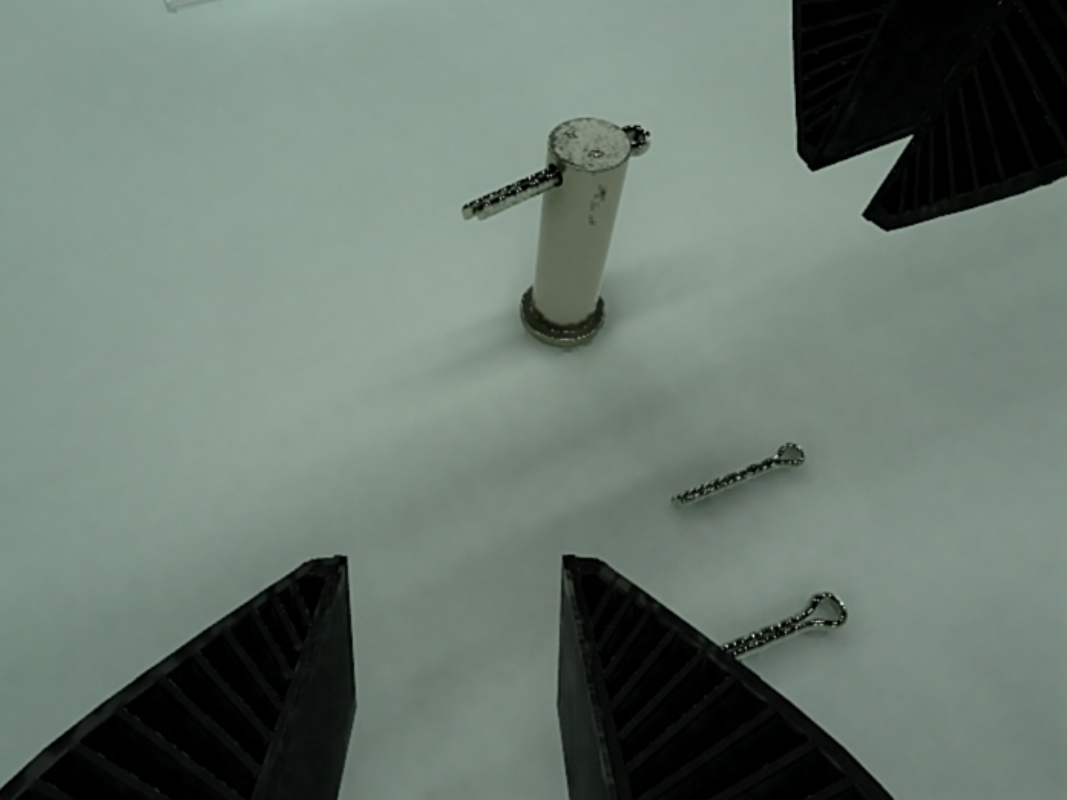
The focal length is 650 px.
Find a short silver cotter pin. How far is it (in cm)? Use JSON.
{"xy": [718, 483], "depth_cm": 17.0}
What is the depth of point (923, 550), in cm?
16.2
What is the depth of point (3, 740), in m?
0.140
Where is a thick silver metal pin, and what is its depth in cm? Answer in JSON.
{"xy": [581, 158], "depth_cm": 14.8}
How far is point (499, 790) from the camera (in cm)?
13.4
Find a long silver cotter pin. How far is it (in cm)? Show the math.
Pixel: (526, 187)
Edge pixels: (463, 217), (560, 173)
Span in pixels = √((560 − 463)² + (217 − 173)²) = 107 px
True span ≈ 2.6 cm
Distance = focal length × true span ÷ span in pixels = 650 × 2.6 ÷ 107 = 15.8 cm
